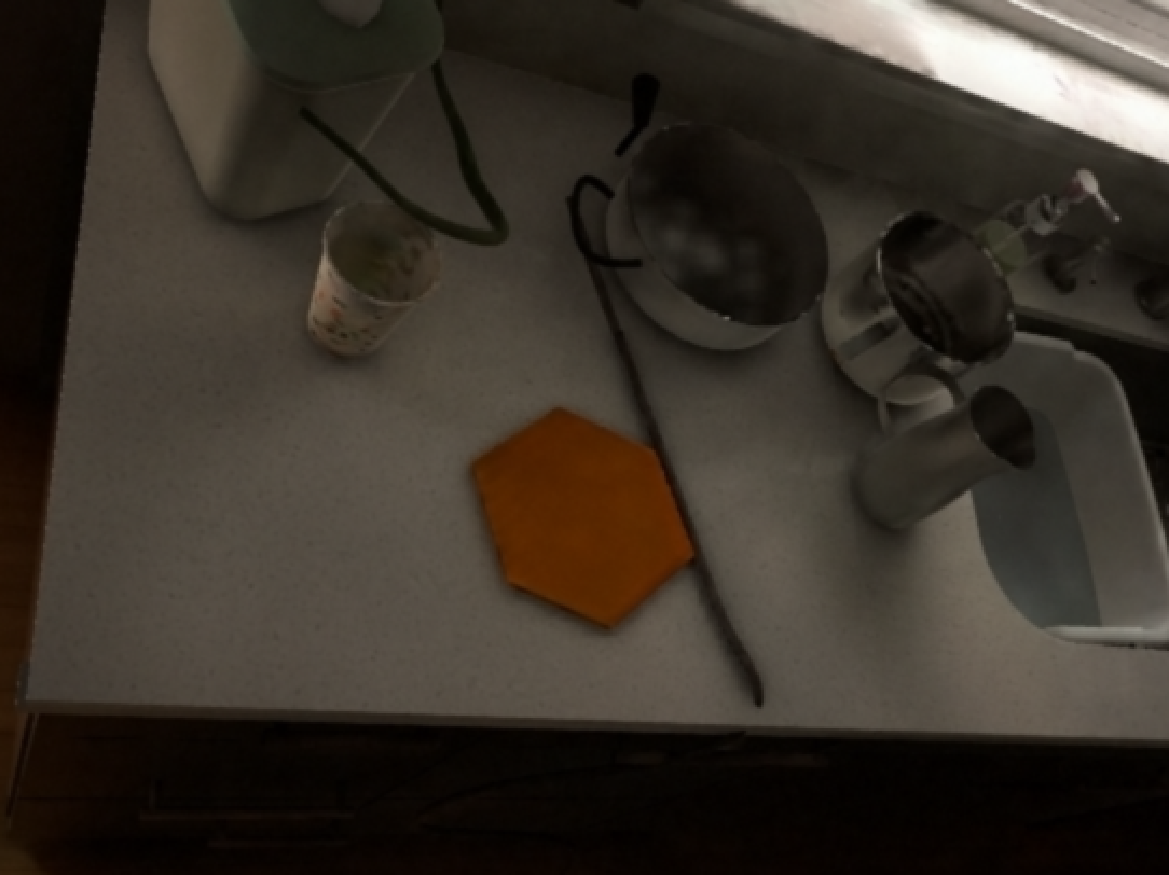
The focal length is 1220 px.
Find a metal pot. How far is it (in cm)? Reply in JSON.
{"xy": [878, 298], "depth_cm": 115.0}
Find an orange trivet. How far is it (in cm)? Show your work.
Position in the image: (574, 537)
Edge pixels: (541, 416), (620, 620)
Size in pixels = √((620 - 541)² + (620 - 416)²) = 219 px
Real size ≈ 18.6 cm
Depth = focal length · real size / size in pixels = 1220 · 18.6 / 219 = 103.6 cm
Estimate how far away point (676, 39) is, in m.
1.15
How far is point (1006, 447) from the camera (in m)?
1.11
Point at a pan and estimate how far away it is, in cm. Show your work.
Position in the image: (734, 255)
Edge pixels: (632, 160), (799, 317)
Size in pixels = √((799 - 632)² + (317 - 160)²) = 229 px
Real size ≈ 21.8 cm
Depth = focal length · real size / size in pixels = 1220 · 21.8 / 229 = 116.1 cm
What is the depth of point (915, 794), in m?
1.68
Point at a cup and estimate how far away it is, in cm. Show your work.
Position in the image: (400, 255)
Edge pixels: (323, 237), (403, 316)
Size in pixels = √((403 - 323)² + (316 - 237)²) = 112 px
Real size ≈ 7.9 cm
Depth = focal length · real size / size in pixels = 1220 · 7.9 / 112 = 86.1 cm
